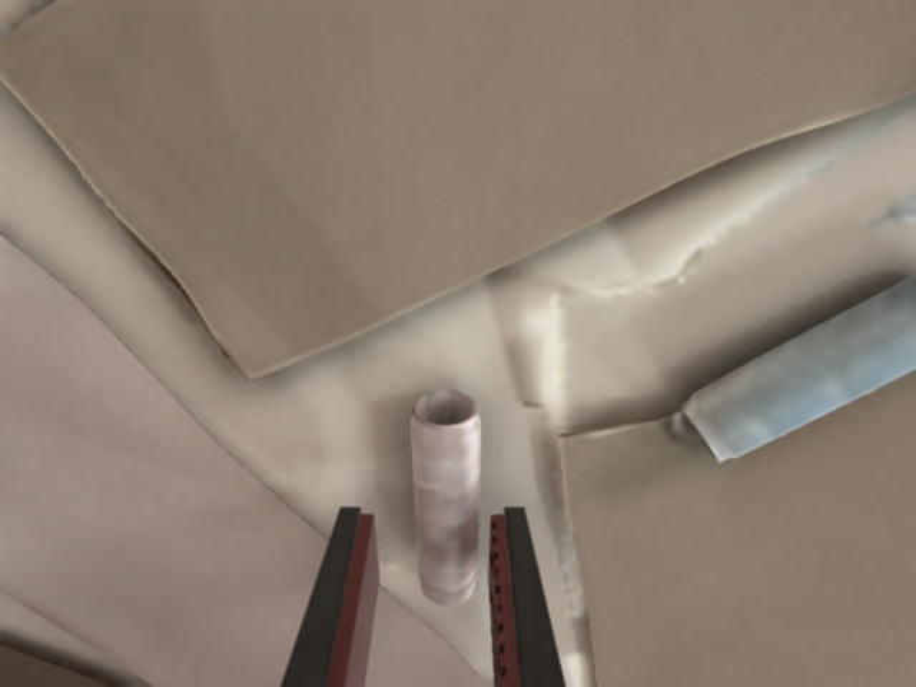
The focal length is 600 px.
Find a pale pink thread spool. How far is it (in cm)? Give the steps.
Pixel: (447, 478)
Endpoints: (413, 497), (479, 497)
Apparent size = 479 - 413 = 66 px
Real size ≈ 1.5 cm
Depth = focal length · real size / apparent size = 600 · 1.5 / 66 = 13.6 cm
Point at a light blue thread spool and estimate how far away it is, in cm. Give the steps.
Pixel: (836, 372)
Endpoints: (795, 337), (833, 410)
Apparent size = √((833 - 795)² + (410 - 337)²) = 82 px
Real size ≈ 1.6 cm
Depth = focal length · real size / apparent size = 600 · 1.6 / 82 = 11.7 cm
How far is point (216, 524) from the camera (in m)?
0.152
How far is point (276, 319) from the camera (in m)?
0.120
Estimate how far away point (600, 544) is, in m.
0.151
